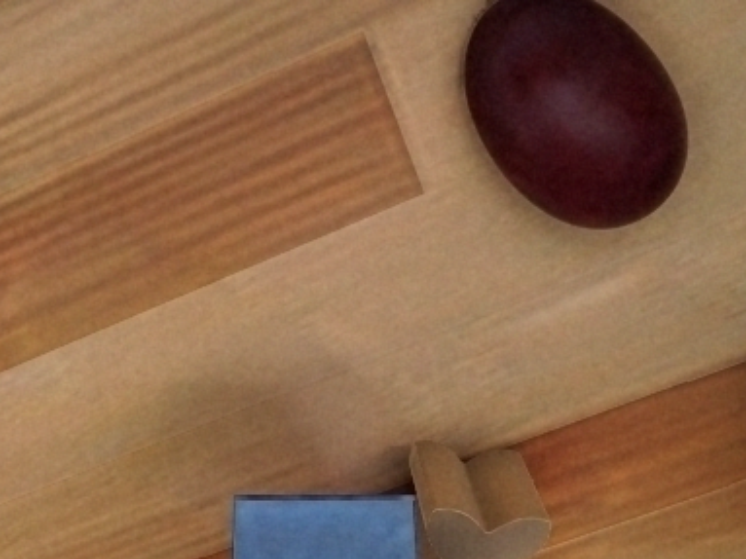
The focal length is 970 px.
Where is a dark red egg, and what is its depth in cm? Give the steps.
Location: (561, 67)
Edge pixels: (481, 15), (665, 200)
Apparent span = √((665 - 481)² + (200 - 15)²) = 261 px
Real span ≈ 4.6 cm
Distance from the camera = focal length × real span / apparent span = 970 × 4.6 / 261 = 17.1 cm
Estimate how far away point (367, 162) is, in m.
0.179
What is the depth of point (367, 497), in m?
0.153
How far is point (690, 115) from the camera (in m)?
0.176
